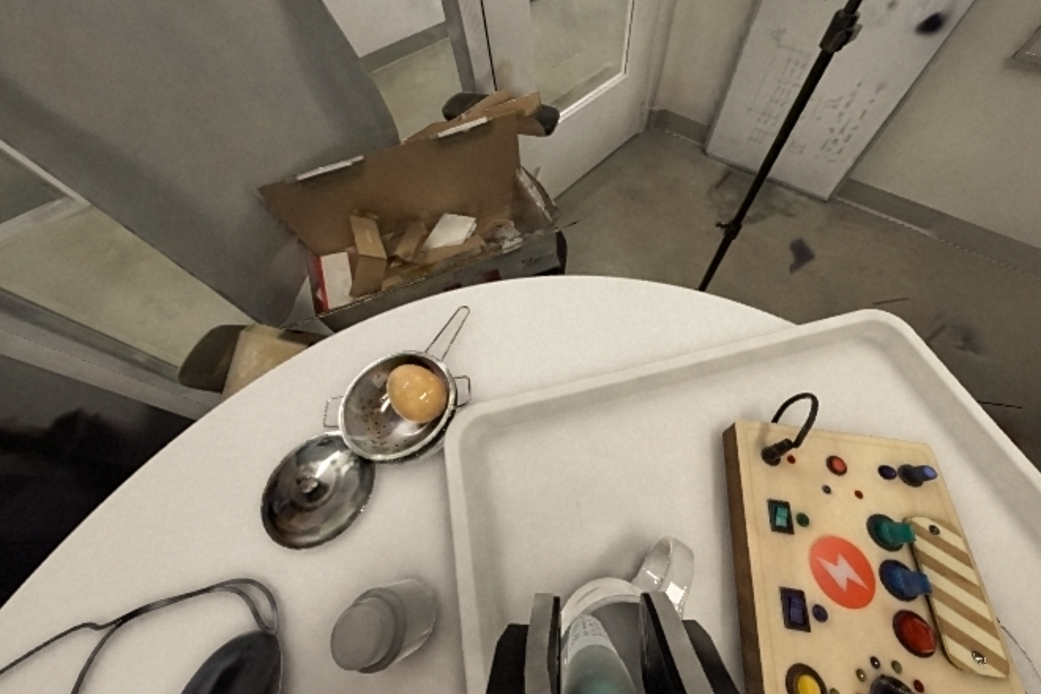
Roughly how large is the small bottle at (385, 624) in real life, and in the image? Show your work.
True size: about 7.3 cm
Edges: (331, 652), (434, 600)
Apparent size = sqrt((434 - 331)^2 + (652 - 600)^2) = 115 px
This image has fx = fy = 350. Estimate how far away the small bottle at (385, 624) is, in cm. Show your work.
Distance from the camera = focal length * true size / apparent size = 350 * 7.3 / 115 = 22.2 cm
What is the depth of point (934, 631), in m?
0.222
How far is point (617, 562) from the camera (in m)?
0.271
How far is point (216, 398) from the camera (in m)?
0.905
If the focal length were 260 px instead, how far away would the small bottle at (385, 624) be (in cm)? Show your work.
Distance from the camera = focal length * true size / apparent size = 260 * 7.3 / 115 = 16.5 cm
